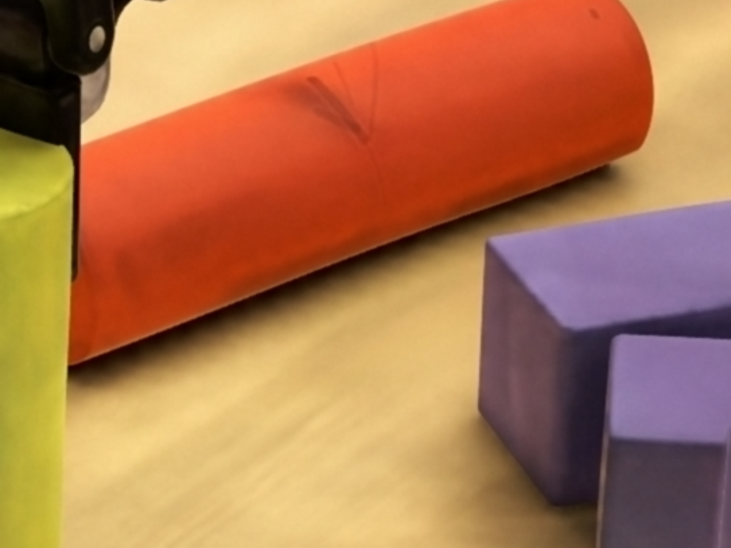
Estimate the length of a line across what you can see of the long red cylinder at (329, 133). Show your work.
Real size ≈ 3.9 cm
Edges: (304, 64), (372, 247)
Size in pixels = sqrt((372 - 304)^2 + (247 - 64)^2) = 195 px
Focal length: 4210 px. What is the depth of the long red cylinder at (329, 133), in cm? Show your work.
Distance = focal length * real size / size in pixels = 4210 * 3.9 / 195 = 84.2 cm
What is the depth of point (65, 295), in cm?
66.8
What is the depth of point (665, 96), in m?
0.92
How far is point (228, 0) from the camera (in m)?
0.96
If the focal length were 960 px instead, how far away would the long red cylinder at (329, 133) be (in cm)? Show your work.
Distance = focal length * real size / size in pixels = 960 * 3.9 / 195 = 19.2 cm
